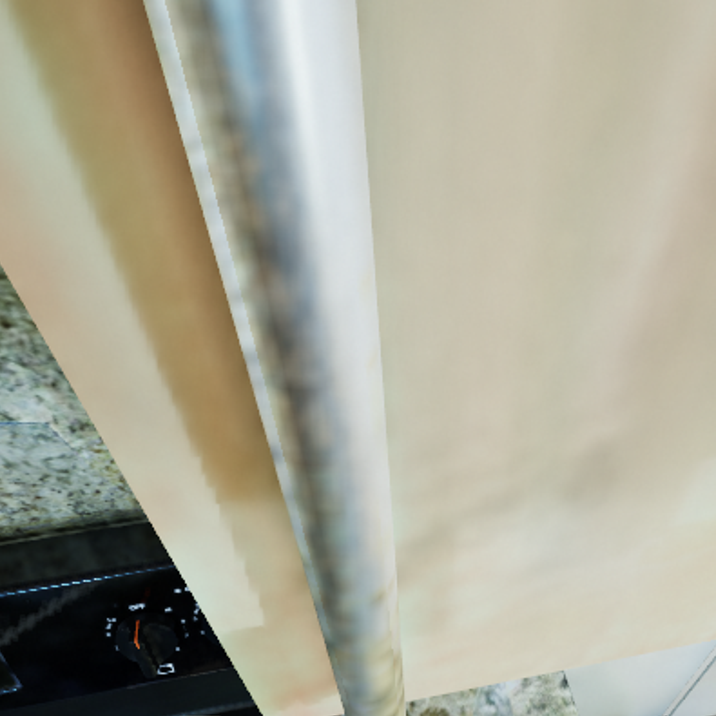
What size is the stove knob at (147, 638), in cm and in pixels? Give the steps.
Physical size ≈ 5.1 cm
Edges: (128, 658), (169, 618)
Size in pixels = √((169 − 128)² + (658 − 618)²) = 57 px
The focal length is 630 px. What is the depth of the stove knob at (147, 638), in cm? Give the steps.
Depth = focal length × physical size / size in pixels = 630 × 5.1 / 57 = 56.4 cm
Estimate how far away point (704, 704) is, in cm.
145.6
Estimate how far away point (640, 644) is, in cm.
21.4
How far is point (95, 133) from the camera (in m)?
0.069
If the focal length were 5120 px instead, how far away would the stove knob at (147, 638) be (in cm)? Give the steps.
Depth = focal length × physical size / size in pixels = 5120 × 5.1 / 57 = 458.1 cm
